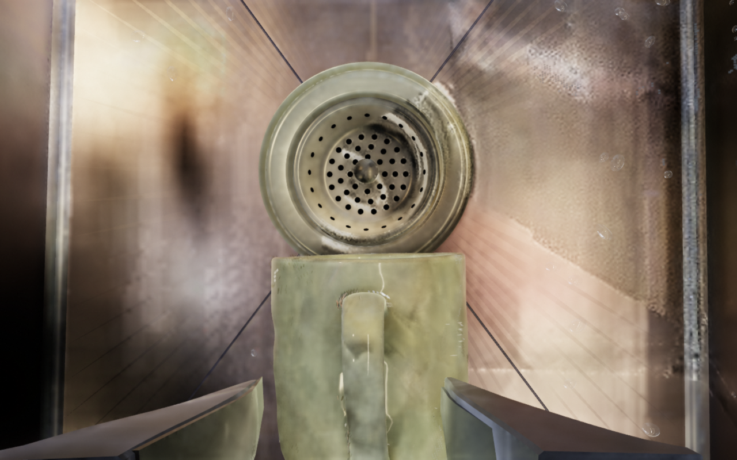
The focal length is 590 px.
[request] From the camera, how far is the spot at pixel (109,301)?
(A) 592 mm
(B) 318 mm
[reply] (B) 318 mm
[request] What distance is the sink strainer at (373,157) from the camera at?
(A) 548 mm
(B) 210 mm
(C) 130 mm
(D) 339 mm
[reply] (D) 339 mm
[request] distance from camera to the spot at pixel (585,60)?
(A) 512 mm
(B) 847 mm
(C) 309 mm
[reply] (C) 309 mm
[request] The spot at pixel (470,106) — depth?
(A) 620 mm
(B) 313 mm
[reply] (B) 313 mm
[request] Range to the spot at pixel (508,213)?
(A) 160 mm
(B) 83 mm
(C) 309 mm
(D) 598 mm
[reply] (C) 309 mm
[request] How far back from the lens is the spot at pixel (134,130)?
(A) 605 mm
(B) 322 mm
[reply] (B) 322 mm
